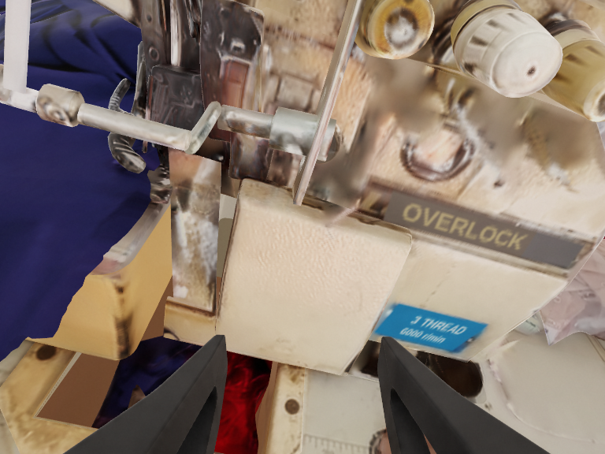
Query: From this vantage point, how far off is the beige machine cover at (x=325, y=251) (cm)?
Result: 15.2 centimeters from the camera.
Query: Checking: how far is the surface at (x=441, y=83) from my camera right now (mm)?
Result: About 129 millimeters from the camera.
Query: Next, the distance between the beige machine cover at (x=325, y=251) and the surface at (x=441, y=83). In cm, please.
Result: About 8.0 centimeters, straight-line.
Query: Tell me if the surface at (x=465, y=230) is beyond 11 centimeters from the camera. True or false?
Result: True.
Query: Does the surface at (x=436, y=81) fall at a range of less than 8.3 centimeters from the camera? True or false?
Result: False.
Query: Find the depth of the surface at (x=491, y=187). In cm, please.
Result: Roughly 15.0 centimeters.
